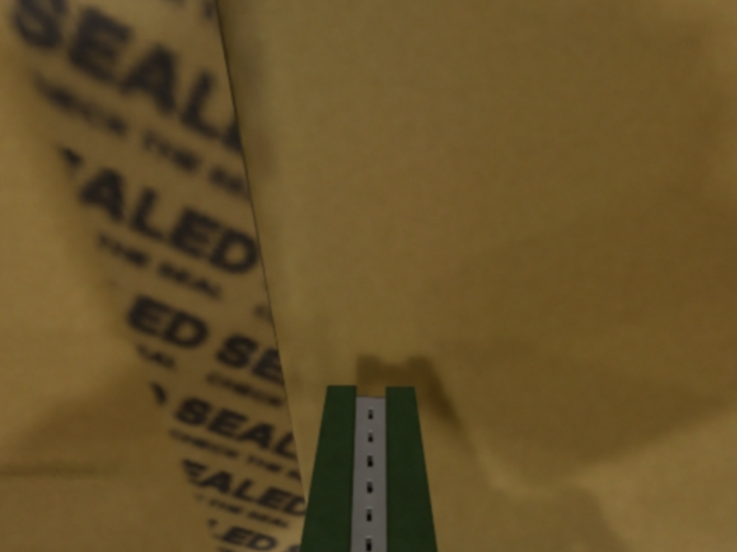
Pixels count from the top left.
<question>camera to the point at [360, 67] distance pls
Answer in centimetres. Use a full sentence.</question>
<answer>Relative to the camera, the point at [360, 67] sits at a depth of 8.8 centimetres.</answer>
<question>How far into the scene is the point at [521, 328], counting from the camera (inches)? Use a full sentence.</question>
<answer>Seen from the camera, the point at [521, 328] lies at a depth of 4.7 inches.</answer>
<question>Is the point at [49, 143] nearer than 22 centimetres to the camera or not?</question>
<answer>Yep</answer>
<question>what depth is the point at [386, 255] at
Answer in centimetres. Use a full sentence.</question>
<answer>The depth of the point at [386, 255] is 10.8 centimetres.</answer>
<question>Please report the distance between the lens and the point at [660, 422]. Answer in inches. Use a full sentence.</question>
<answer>Seen from the camera, the point at [660, 422] lies at a depth of 5.5 inches.</answer>
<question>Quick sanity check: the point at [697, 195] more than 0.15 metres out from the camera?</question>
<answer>Nope</answer>
